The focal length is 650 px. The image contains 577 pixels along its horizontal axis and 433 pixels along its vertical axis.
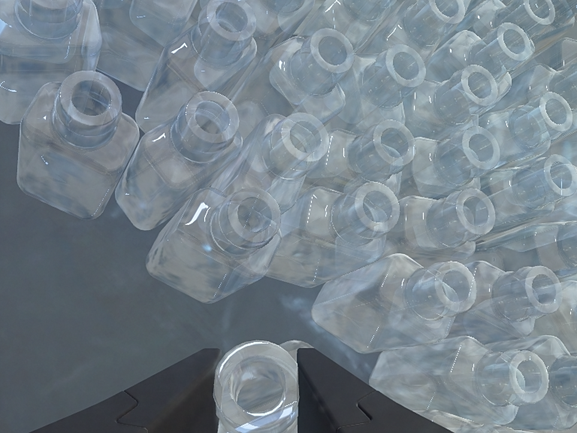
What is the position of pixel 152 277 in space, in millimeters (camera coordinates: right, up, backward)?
(-55, -25, -265)

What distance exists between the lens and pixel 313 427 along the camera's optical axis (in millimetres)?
112

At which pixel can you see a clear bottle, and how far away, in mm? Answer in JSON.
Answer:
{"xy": [359, 307], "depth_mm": 248}

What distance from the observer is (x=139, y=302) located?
0.855 ft

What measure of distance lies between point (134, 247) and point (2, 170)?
5.9 cm

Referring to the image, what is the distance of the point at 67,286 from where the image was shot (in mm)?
252

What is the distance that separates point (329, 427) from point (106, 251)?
18.3 cm

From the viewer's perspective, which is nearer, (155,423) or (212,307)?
(155,423)

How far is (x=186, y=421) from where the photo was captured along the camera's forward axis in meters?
0.111

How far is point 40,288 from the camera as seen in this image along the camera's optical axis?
0.248 m

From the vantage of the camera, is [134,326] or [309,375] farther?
[134,326]

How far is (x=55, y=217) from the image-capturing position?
25.7 centimetres

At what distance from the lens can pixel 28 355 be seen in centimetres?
24.0

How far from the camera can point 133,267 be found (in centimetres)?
26.3

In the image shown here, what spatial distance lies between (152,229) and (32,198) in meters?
0.048

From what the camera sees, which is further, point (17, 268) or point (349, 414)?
point (17, 268)

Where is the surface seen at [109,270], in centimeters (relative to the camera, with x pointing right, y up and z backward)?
(-7.1, -2.1, -25.9)
